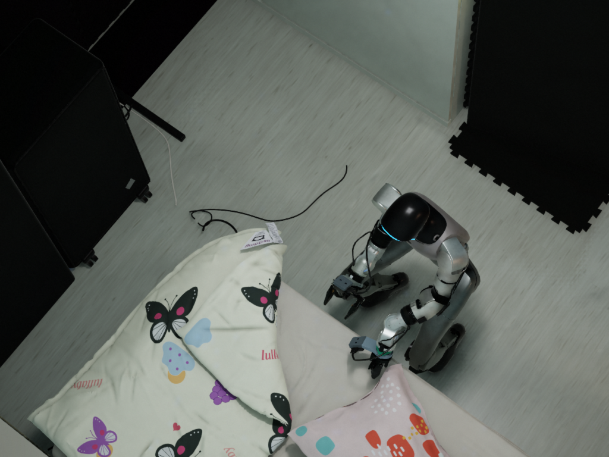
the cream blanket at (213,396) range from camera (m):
4.49
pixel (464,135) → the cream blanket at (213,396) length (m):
1.50
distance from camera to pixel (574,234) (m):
5.16
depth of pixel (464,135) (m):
5.32
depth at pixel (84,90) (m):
4.41
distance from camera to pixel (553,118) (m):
4.99
